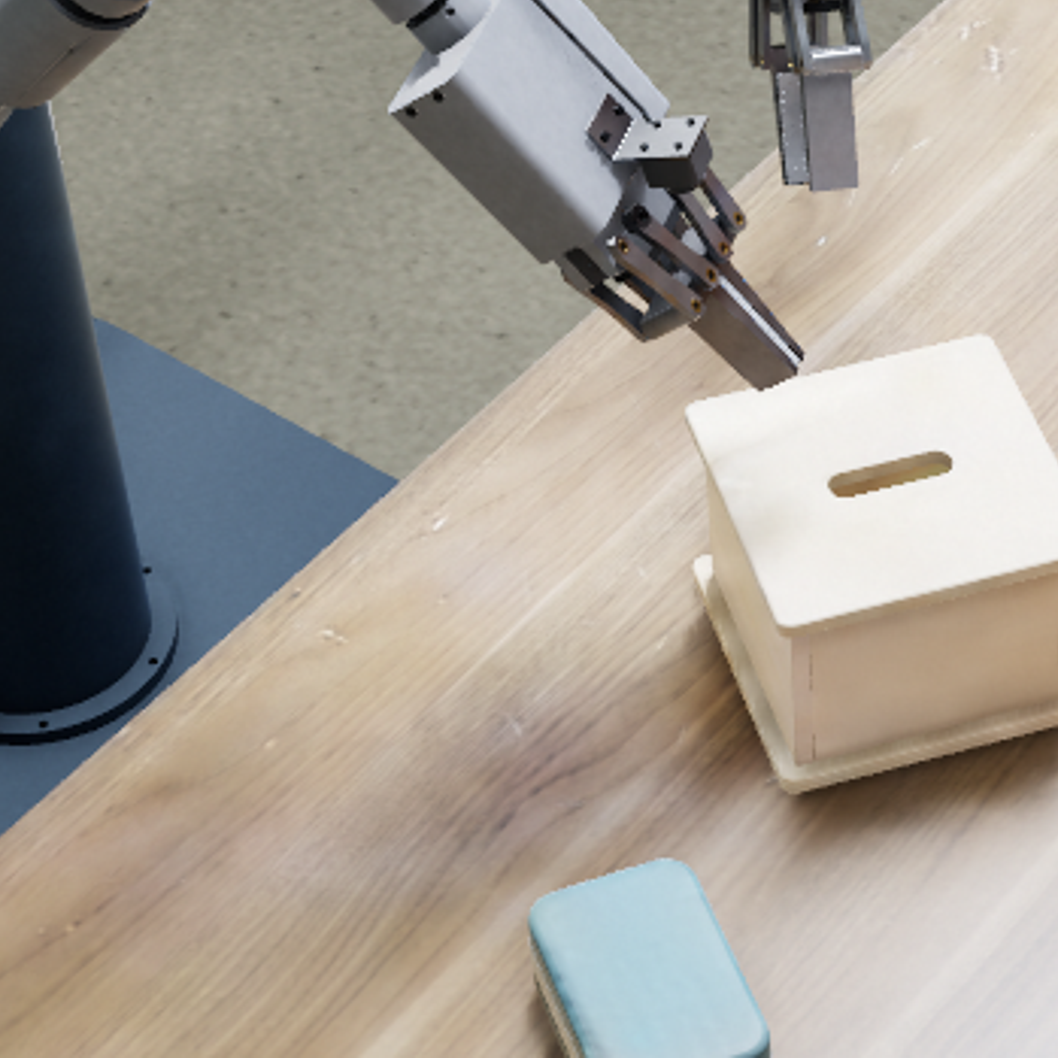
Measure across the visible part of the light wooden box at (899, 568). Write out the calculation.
Actual span ≈ 18.4 cm
Edges: (847, 367), (947, 754)
Span in pixels = √((947 − 847)² + (754 − 367)²) = 400 px
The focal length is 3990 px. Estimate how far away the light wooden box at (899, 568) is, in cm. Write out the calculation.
Depth = focal length × actual span / span in pixels = 3990 × 18.4 / 400 = 183.5 cm
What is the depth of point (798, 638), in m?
1.74
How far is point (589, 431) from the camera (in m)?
1.98
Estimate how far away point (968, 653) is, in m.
1.78
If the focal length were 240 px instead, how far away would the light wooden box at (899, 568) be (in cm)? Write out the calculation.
Depth = focal length × actual span / span in pixels = 240 × 18.4 / 400 = 11.0 cm
